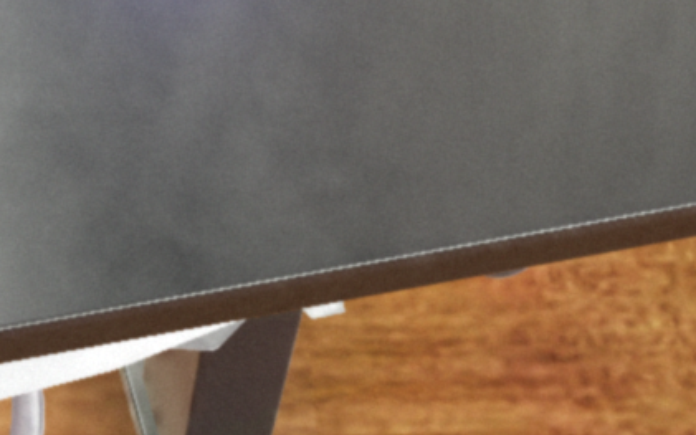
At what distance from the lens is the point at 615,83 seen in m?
0.504

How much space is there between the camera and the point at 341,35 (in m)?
0.501

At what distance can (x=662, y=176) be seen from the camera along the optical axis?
1.616 ft

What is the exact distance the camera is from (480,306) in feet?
4.664

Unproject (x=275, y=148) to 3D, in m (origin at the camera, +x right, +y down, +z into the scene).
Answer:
(-0.016, -0.015, 0.482)

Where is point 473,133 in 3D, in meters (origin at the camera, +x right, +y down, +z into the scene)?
(0.027, -0.018, 0.492)

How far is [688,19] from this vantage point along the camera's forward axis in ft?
1.695

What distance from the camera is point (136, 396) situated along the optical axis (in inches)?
49.34

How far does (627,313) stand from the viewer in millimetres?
1435

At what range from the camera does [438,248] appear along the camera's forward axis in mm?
475

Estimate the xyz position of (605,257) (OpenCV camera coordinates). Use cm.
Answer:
(16.7, 2.6, 145.5)

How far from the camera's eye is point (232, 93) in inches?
19.23
